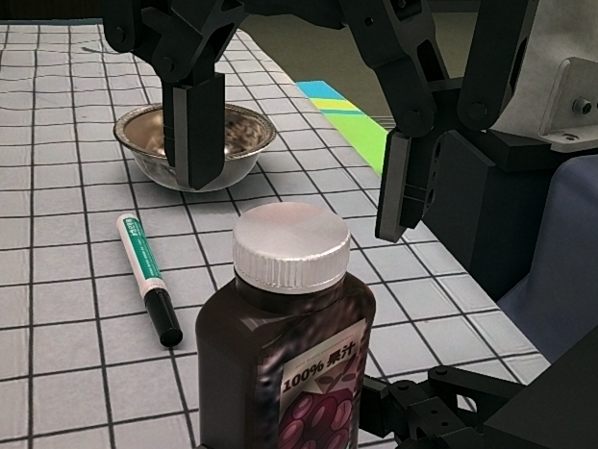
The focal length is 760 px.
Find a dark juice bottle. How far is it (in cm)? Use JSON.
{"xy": [312, 392], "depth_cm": 28.1}
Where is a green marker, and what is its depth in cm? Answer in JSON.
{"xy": [130, 242], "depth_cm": 52.8}
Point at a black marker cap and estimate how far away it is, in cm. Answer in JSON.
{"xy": [156, 301], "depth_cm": 46.8}
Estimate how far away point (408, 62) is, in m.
0.213
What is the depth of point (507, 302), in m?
0.798
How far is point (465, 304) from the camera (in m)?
0.521
